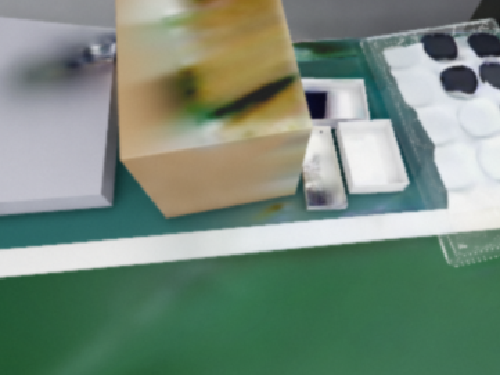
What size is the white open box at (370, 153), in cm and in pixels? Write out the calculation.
Actual size ≈ 14.6 cm
Edge pixels: (363, 120), (379, 192)
Size in pixels = √((379 - 363)² + (192 - 120)²) = 74 px
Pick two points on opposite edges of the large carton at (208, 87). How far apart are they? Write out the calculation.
Actual size ≈ 23.4 cm
Edge pixels: (118, 98), (300, 76)
Size in pixels = √((300 - 118)² + (98 - 76)²) = 183 px
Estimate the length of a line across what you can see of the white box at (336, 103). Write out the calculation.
Actual size ≈ 9.0 cm
Edge pixels: (332, 78), (339, 121)
Size in pixels = √((339 - 332)² + (121 - 78)²) = 44 px
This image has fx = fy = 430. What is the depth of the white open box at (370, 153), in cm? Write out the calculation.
Depth = focal length · actual size / size in pixels = 430 · 14.6 / 74 = 84.8 cm
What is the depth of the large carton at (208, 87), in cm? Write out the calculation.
Depth = focal length · actual size / size in pixels = 430 · 23.4 / 183 = 55.0 cm
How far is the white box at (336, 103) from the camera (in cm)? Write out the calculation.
Depth = focal length · actual size / size in pixels = 430 · 9.0 / 44 = 88.0 cm
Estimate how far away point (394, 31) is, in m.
2.028
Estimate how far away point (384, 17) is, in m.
2.065
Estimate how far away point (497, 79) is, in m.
0.931
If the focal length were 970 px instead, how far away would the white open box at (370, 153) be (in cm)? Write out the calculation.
Depth = focal length · actual size / size in pixels = 970 · 14.6 / 74 = 191.4 cm
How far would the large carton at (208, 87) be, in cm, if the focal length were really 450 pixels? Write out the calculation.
Depth = focal length · actual size / size in pixels = 450 · 23.4 / 183 = 57.5 cm
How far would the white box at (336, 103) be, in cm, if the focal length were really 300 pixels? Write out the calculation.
Depth = focal length · actual size / size in pixels = 300 · 9.0 / 44 = 61.4 cm
